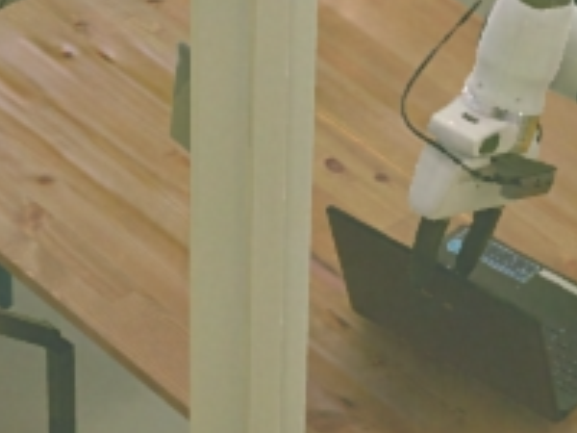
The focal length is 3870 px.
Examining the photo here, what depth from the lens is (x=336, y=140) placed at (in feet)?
15.24

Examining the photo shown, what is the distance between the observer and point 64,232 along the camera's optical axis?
177.39 inches

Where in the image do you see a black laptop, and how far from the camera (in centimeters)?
[506, 342], 417.2 centimeters

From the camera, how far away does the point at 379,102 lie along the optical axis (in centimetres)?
470.3

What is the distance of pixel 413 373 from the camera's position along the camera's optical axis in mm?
4328

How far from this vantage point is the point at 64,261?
14.653 feet

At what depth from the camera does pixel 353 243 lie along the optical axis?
4.25 m

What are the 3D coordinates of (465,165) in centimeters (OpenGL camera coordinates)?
(18.6, 5.3, -405.7)

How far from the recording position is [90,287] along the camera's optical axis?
4432 mm

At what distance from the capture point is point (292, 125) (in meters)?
3.29
